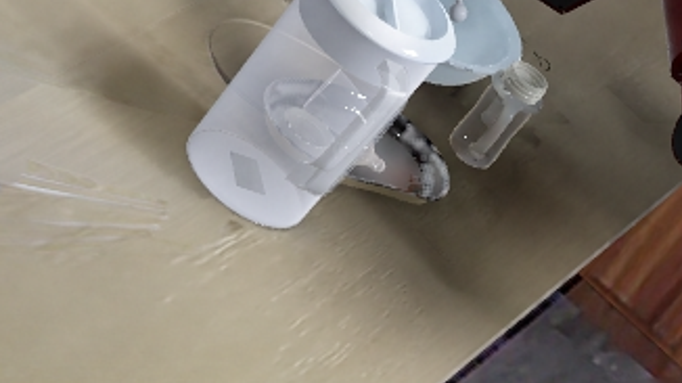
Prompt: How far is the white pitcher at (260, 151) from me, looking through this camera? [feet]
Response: 10.6ft

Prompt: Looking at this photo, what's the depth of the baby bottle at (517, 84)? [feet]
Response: 11.6ft

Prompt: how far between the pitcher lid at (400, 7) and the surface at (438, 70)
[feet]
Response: 1.1ft

